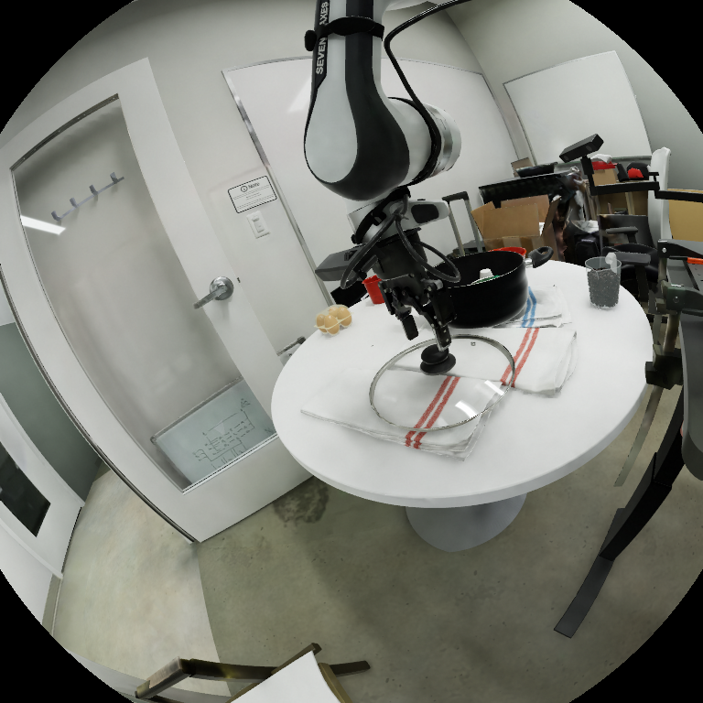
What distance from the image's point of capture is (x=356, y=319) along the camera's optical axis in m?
0.87

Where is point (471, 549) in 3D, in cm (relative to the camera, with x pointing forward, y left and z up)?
(71.8, -39.4, -64.9)

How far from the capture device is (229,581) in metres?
0.87

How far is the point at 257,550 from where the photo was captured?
998 millimetres

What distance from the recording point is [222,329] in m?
0.99

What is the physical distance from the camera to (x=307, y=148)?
7.90 inches

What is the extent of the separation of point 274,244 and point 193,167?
539 mm

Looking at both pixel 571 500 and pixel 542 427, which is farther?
pixel 571 500

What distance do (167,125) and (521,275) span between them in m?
1.27

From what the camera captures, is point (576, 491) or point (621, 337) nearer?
point (621, 337)

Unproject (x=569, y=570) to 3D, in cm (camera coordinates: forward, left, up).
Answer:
(48.3, -64.7, -64.9)

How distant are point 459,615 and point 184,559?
4.289 ft

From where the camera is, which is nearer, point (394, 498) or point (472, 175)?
point (394, 498)

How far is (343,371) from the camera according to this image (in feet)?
1.96

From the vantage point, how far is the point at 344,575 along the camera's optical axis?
0.80 metres

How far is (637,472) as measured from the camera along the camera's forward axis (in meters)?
0.58

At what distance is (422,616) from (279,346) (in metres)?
1.24
